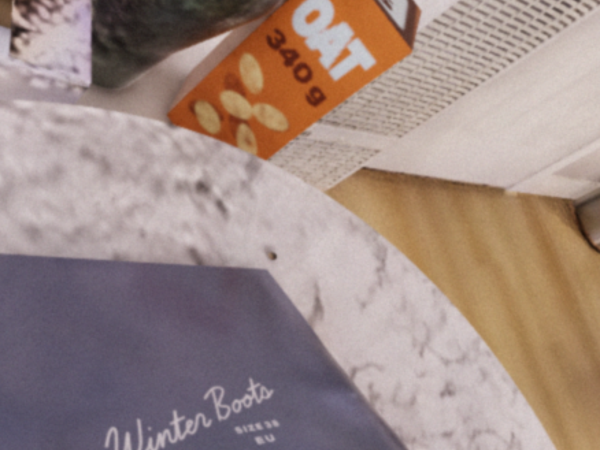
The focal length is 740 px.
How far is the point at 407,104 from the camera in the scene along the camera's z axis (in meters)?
1.56

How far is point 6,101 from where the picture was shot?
0.55 m

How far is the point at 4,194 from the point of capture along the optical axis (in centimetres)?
52.1

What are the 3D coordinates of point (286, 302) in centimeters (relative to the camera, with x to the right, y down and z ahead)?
(-1.0, 6.2, 59.5)

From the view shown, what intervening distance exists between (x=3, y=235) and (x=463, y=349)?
50.6cm

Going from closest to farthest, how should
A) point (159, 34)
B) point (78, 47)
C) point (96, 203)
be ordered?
point (96, 203)
point (78, 47)
point (159, 34)

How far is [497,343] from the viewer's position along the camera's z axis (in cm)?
231.9

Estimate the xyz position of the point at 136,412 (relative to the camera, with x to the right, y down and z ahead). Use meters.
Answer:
(-0.091, 0.104, 0.424)

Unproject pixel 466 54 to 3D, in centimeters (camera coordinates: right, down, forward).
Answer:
(32.4, -33.4, 142.3)

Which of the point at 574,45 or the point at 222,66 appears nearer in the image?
the point at 222,66

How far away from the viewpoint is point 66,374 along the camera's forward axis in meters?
0.42

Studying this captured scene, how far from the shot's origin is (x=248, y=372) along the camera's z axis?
50.1 cm

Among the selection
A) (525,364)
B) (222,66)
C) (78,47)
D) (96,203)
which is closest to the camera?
(96,203)

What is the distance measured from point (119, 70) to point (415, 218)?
1637 millimetres

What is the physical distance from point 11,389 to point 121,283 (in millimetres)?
126

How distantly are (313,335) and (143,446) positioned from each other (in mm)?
193

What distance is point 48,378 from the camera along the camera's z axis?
41.0 cm

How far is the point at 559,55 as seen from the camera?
188.4 cm

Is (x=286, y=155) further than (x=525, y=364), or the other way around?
(x=525, y=364)

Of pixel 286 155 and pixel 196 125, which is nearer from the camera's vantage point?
pixel 196 125

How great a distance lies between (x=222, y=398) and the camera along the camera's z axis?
0.47m

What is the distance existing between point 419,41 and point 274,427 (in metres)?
1.04

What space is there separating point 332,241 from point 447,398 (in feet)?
0.65
